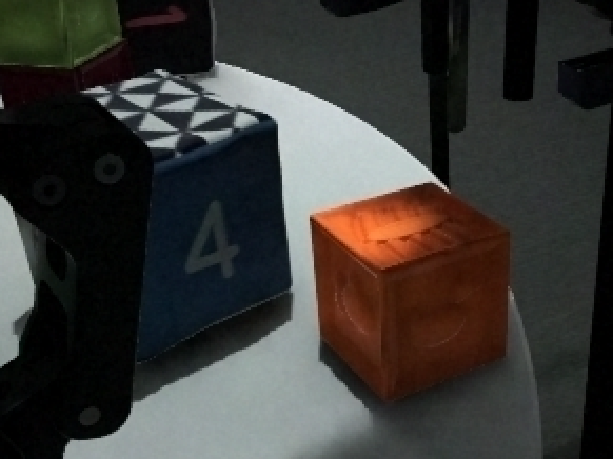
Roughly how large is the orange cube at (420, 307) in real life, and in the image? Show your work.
Actual span: about 7.5 cm
Endpoints: (389, 191), (441, 380)
Span in pixels = sqrt((441 - 389)^2 + (380 - 191)^2) = 196 px
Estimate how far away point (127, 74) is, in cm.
56.3
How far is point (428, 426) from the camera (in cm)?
33.2
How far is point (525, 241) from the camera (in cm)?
206.1
